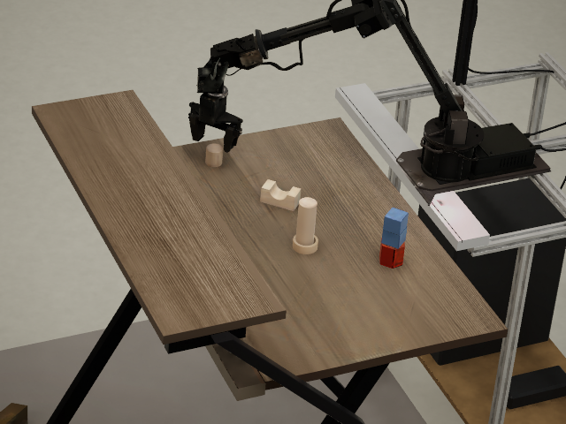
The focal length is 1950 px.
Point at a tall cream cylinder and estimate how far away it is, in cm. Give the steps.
Location: (304, 206)
Edges: (304, 245), (308, 197)
Size in pixels = sqrt((308 - 304)^2 + (245 - 197)^2) = 48 px
True size ≈ 8.2 cm
Depth = focal length * true size / size in pixels = 1950 * 8.2 / 48 = 333.1 cm
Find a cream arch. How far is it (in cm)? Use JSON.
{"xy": [291, 196], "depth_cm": 324.4}
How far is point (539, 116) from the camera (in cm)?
381.8
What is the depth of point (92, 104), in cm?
324.3
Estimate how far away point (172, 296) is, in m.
2.837
